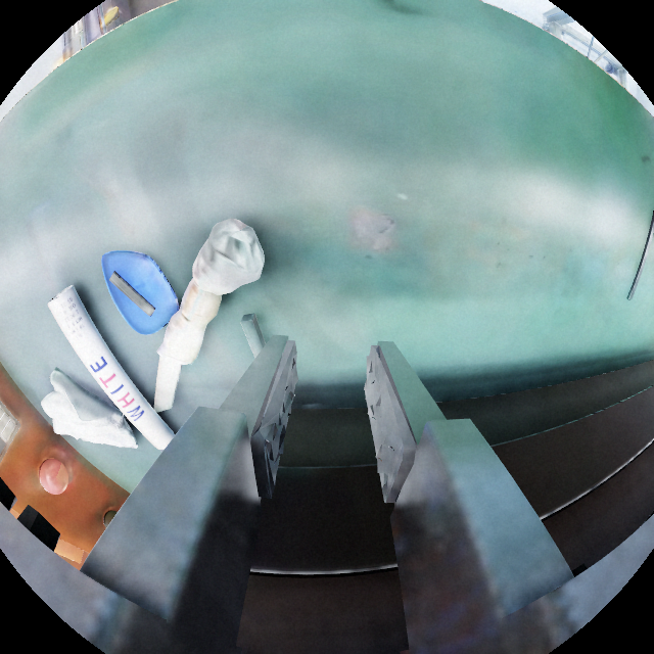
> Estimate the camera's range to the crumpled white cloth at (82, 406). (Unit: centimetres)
11.8
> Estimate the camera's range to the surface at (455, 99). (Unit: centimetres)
5.9
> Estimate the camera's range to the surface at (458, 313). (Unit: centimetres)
10.7
